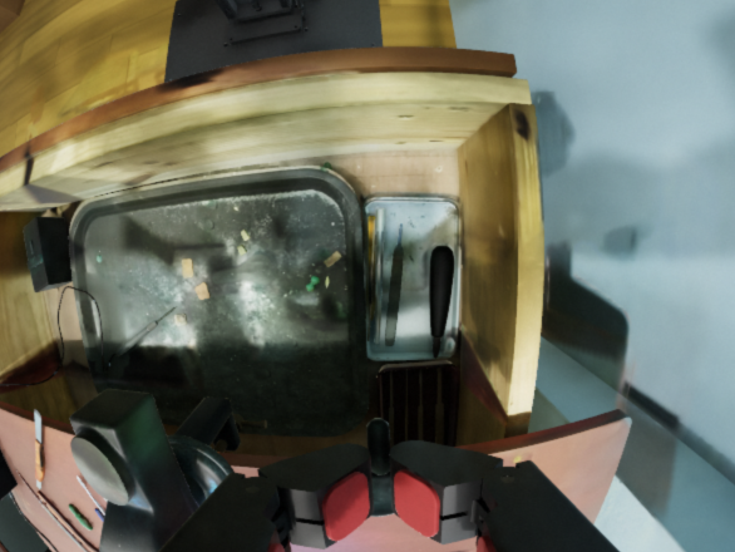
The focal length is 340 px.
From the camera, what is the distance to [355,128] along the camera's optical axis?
268mm

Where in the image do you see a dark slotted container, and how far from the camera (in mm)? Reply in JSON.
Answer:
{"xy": [384, 376], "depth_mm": 394}

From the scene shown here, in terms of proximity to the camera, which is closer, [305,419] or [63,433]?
[63,433]

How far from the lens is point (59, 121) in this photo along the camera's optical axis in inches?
37.79

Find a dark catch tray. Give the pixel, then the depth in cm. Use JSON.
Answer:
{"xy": [141, 238], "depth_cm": 36.8}

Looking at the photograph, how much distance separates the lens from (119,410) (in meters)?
0.13

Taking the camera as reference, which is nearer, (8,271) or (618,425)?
(618,425)

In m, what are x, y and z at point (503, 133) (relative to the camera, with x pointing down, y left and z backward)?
(-0.109, -0.104, -0.226)

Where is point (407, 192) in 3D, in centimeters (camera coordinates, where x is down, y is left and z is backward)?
(-9.4, -4.4, -36.7)

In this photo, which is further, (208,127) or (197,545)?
(208,127)

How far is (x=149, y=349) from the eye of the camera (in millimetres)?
388

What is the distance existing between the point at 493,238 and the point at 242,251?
0.27 metres

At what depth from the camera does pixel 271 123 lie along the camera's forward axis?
9.13 inches

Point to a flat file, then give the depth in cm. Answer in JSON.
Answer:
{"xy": [391, 326], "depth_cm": 38.2}

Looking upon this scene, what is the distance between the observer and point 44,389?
1.142 ft

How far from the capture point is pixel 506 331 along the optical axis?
250 millimetres

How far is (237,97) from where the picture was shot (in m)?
0.21

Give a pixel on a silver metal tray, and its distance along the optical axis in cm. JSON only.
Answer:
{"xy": [423, 222], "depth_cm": 36.9}

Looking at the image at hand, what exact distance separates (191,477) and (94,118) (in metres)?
0.30

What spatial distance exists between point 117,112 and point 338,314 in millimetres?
307
